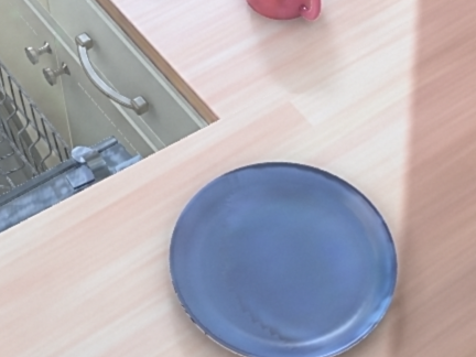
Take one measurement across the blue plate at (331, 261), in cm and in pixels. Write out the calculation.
True span ~ 20.7 cm
Edge pixels: (169, 263), (397, 263)
Apparent span = 397 - 169 = 228 px
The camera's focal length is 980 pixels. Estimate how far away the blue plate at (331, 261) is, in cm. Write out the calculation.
Depth = focal length * true span / apparent span = 980 * 20.7 / 228 = 89.0 cm
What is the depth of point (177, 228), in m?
0.896
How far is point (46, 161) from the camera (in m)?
1.821
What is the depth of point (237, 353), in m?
0.837
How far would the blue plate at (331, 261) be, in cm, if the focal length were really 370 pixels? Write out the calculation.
Depth = focal length * true span / apparent span = 370 * 20.7 / 228 = 33.6 cm
